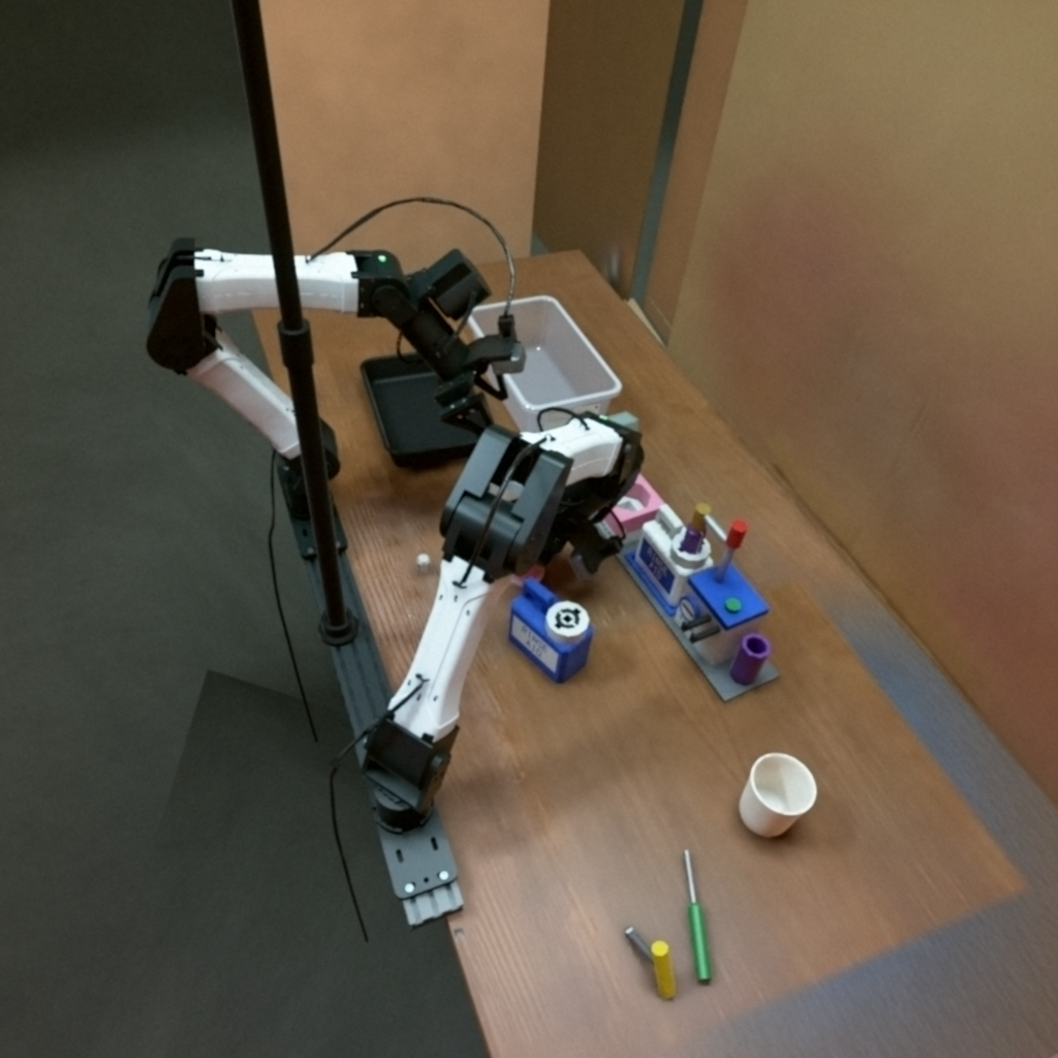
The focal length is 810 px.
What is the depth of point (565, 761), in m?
1.025
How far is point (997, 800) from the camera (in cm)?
103.2
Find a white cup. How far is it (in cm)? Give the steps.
Location: (781, 792)
Opposite edges: (745, 822), (802, 765)
Apparent size = sqrt((802 - 745)^2 + (822 - 765)^2) = 81 px
True size ≈ 10.0 cm
Depth = focal length * true size / apparent size = 810 * 10.0 / 81 = 100.0 cm
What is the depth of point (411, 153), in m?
1.890
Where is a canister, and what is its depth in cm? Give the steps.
Location: (536, 619)
Opposite edges: (516, 597), (586, 661)
Apparent size = sqrt((586 - 516)^2 + (661 - 597)^2) = 95 px
True size ≈ 13.0 cm
Depth = focal length * true size / apparent size = 810 * 13.0 / 95 = 110.8 cm
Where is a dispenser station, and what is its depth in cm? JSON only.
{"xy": [719, 622], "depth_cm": 107.3}
